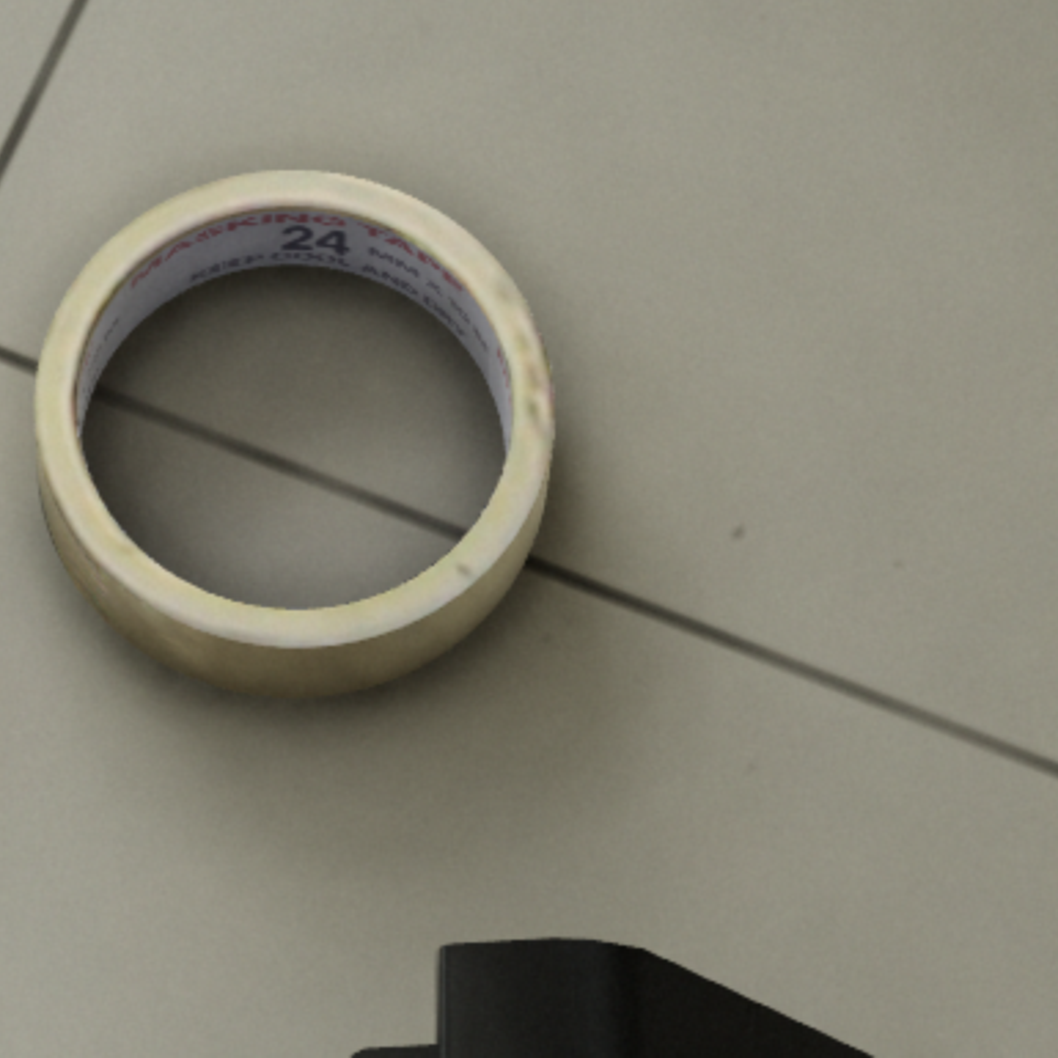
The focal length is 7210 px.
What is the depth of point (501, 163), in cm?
131.9
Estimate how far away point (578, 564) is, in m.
1.290
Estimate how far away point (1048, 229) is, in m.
1.322
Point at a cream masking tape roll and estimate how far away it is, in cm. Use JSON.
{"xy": [292, 641], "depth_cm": 125.3}
